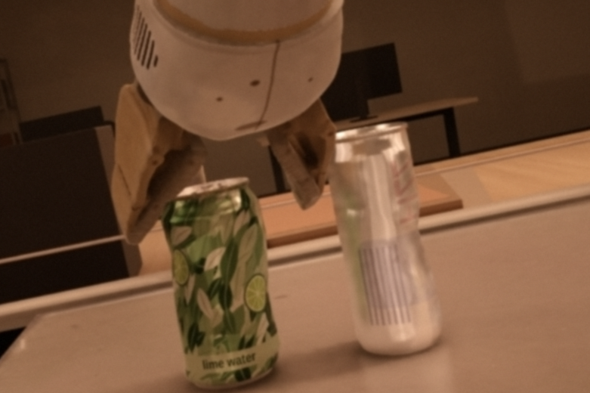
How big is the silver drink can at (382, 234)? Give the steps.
Physical size ≈ 13.8 cm
Edges: (363, 127), (403, 354)
Apparent size = sqrt((403 - 363)^2 + (354 - 127)^2) = 230 px
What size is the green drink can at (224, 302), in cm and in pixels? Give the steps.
Physical size ≈ 12.4 cm
Edges: (206, 182), (238, 386)
Apparent size = sqrt((238 - 206)^2 + (386 - 182)^2) = 206 px
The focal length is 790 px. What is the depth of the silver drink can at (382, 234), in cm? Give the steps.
Depth = focal length * physical size / apparent size = 790 * 13.8 / 230 = 47.4 cm
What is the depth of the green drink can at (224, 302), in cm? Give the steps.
Depth = focal length * physical size / apparent size = 790 * 12.4 / 206 = 47.6 cm
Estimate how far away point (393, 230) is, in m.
0.46
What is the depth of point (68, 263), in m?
1.42
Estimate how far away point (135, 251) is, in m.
1.59
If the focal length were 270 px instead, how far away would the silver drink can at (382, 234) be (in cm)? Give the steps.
Depth = focal length * physical size / apparent size = 270 * 13.8 / 230 = 16.2 cm
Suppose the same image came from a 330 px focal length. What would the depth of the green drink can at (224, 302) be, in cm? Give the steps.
Depth = focal length * physical size / apparent size = 330 * 12.4 / 206 = 19.9 cm
